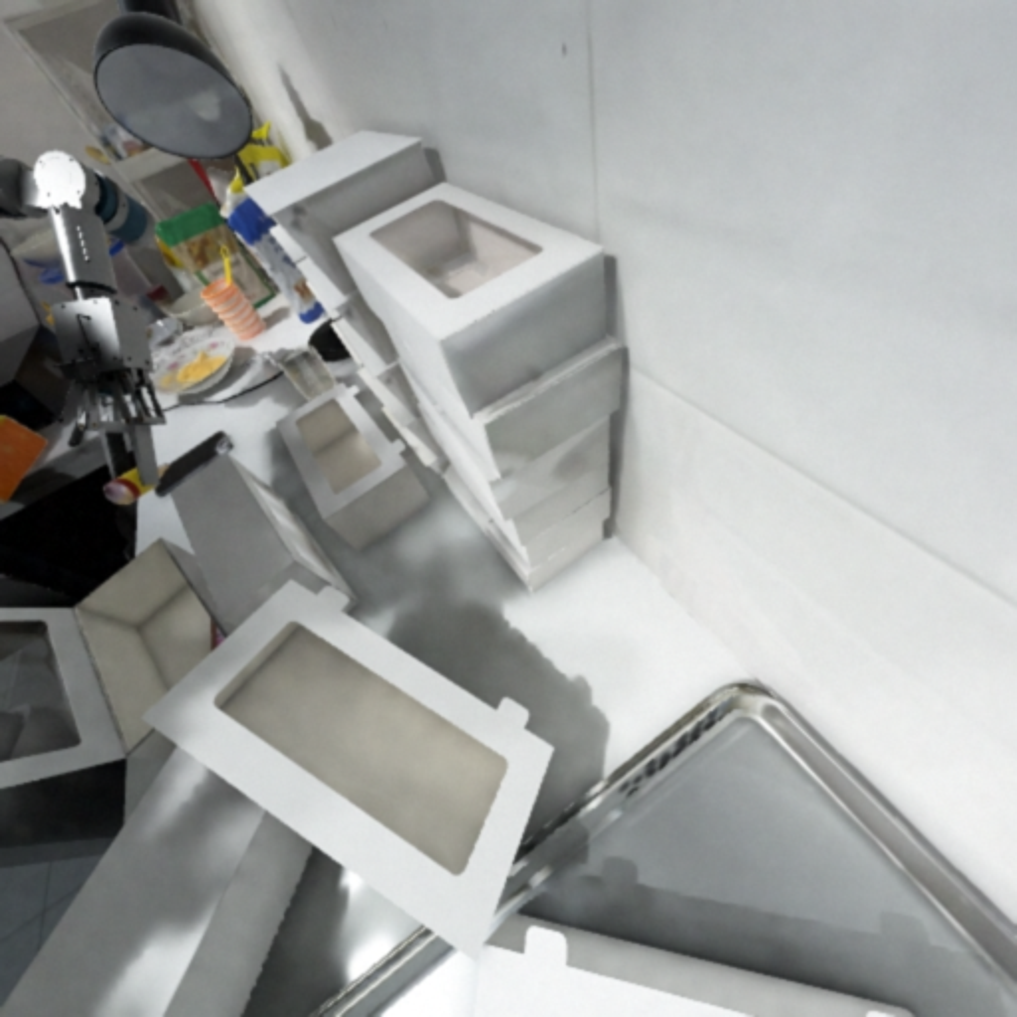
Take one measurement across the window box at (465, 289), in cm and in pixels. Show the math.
Physical span ≈ 13.6 cm
Edges: (393, 333), (564, 230)
Span in the image = √((564 - 393)² + (333 - 230)²) = 200 px
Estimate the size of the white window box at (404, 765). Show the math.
Physical span ≈ 25.2 cm
Edges: (228, 637), (518, 848)
Span in the image = √((518 - 228)² + (848 - 637)²) = 359 px
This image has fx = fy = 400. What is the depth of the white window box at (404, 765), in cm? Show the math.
Depth = focal length × physical span / span in the image = 400 × 25.2 / 359 = 28.1 cm
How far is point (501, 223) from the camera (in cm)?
26.2
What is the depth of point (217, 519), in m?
0.47
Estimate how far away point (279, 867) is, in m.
0.33
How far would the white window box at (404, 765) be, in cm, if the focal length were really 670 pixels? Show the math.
Depth = focal length × physical span / span in the image = 670 × 25.2 / 359 = 47.0 cm
